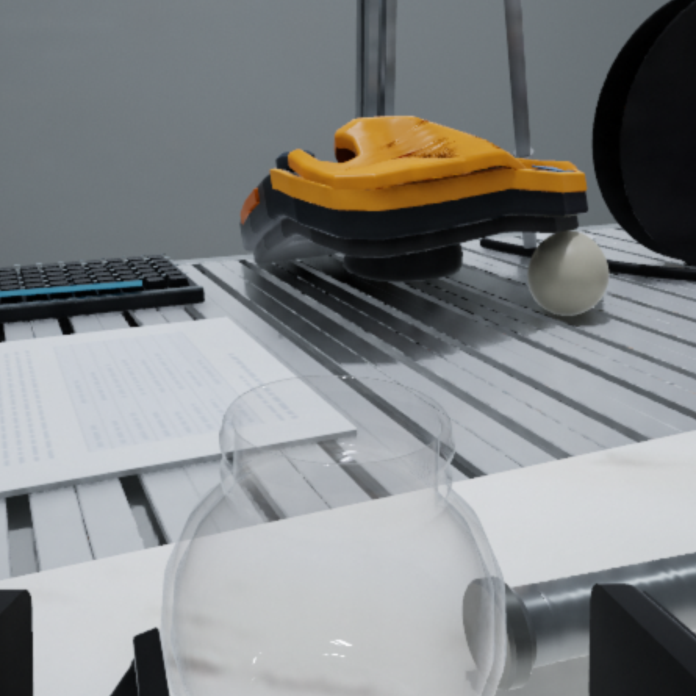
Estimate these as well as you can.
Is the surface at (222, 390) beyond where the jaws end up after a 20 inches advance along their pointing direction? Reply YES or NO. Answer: NO
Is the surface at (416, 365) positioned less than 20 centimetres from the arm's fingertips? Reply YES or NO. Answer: NO
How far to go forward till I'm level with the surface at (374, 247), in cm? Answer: 33.1 centimetres
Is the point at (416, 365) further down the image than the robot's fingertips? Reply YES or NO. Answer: NO
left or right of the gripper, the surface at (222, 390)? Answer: Left
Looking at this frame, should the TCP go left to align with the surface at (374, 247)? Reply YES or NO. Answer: NO
